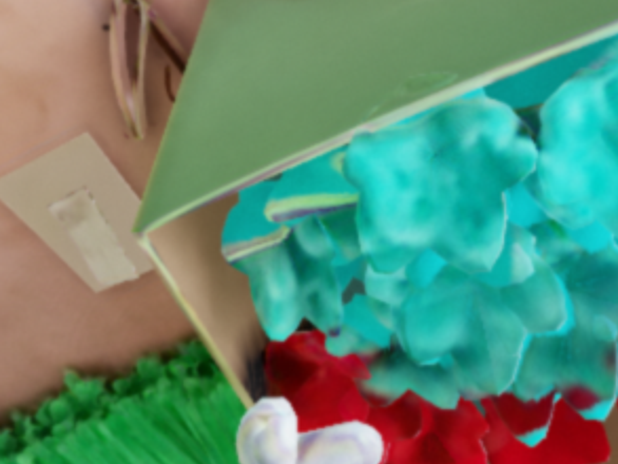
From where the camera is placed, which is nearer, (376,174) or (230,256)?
(376,174)

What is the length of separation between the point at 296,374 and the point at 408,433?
37 millimetres

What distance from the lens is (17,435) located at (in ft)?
1.297

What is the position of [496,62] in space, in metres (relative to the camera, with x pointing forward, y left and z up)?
(0.119, -0.032, 0.030)

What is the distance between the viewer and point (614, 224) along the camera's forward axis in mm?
130

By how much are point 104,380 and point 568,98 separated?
0.315 metres

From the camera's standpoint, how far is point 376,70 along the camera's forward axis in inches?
5.44

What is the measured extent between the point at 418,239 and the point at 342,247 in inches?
1.36

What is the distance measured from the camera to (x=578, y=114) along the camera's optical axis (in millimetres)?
126

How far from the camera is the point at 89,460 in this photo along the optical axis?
14.60 inches

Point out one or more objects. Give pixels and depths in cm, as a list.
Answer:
- teal flower [431,169]: 13.3 cm
- flat rectangle [49,176]: 30.0 cm

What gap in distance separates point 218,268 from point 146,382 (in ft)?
0.631

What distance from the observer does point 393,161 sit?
0.127 m

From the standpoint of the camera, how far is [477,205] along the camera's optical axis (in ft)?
0.430

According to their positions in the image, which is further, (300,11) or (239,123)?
(300,11)

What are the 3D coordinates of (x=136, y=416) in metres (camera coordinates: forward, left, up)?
(0.347, 0.084, -0.089)

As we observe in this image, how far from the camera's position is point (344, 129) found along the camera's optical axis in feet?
0.407

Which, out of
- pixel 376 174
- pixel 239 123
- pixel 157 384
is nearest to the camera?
pixel 376 174
